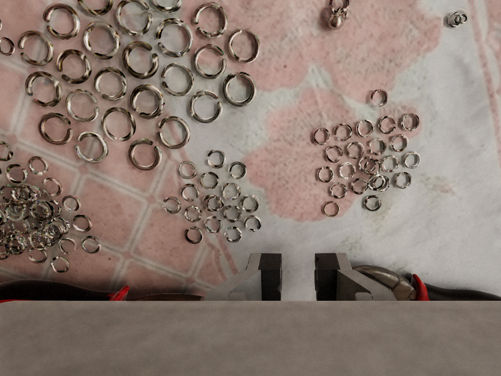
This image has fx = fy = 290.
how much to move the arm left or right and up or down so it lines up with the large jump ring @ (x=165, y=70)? left by 62 millimetres, then up by 92 millimetres
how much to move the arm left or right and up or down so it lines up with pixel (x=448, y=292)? right by 83 millimetres, then down by 24 millimetres
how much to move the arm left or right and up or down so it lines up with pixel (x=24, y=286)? left by 142 millimetres, then down by 16 millimetres
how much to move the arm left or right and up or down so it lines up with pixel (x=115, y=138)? left by 90 millimetres, then up by 60 millimetres
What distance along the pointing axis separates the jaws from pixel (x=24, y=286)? roughly 5 millimetres
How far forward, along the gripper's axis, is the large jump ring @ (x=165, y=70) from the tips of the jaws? roughly 15 millimetres
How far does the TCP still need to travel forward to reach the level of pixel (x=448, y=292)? roughly 12 millimetres
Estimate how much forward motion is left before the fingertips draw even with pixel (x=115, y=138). roughly 14 millimetres
